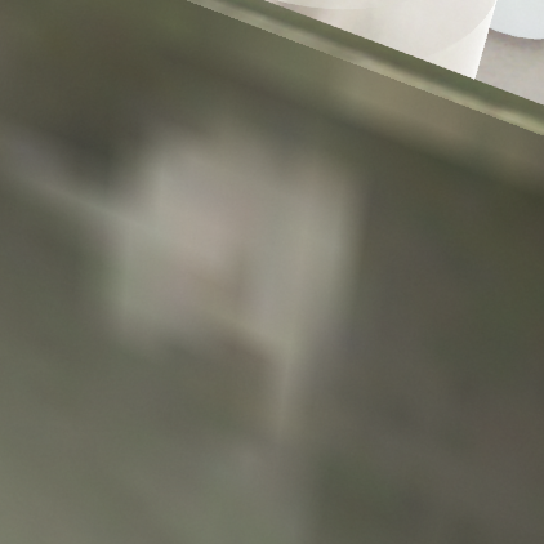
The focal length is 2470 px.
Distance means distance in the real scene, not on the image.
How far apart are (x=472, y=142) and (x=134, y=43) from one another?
43 millimetres

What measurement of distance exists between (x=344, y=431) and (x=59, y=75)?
59mm

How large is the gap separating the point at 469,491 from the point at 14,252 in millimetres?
67

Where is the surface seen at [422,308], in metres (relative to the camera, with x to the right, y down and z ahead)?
(0.018, 0.004, 0.296)

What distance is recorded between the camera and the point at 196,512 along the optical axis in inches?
13.39

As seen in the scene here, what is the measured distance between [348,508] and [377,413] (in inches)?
0.76

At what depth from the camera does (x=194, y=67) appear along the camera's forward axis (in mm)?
290

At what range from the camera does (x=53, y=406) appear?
1.117ft

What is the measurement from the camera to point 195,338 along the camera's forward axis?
12.54 inches

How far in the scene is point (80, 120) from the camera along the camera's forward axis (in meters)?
0.304

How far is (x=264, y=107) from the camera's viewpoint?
11.35 inches

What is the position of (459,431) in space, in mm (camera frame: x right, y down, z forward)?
(23, 20, 306)

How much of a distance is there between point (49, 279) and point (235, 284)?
0.029 m

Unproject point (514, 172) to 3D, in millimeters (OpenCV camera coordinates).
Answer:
(27, -11, 277)

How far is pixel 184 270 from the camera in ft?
1.022

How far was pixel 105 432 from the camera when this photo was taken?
33.9 centimetres

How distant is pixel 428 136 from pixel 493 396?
38 millimetres

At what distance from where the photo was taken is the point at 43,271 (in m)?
0.324
